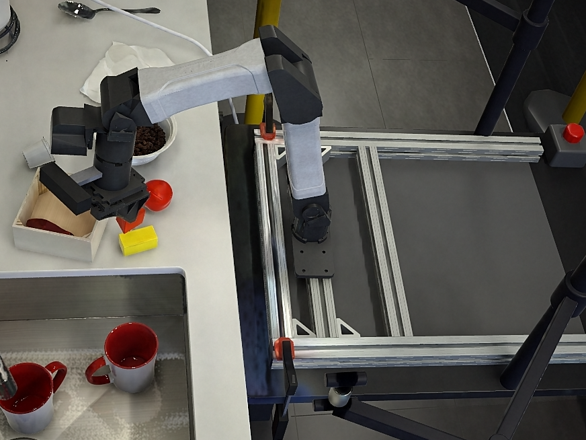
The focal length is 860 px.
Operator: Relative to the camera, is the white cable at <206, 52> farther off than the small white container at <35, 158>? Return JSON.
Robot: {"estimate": true}
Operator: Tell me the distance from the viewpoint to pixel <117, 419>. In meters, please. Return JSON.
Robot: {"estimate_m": 1.49}
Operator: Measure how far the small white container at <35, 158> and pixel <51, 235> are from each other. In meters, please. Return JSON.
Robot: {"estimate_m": 0.19}
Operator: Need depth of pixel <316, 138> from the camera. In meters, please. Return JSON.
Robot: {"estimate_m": 1.33}
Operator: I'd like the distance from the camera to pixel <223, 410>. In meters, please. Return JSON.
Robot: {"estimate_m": 1.34}
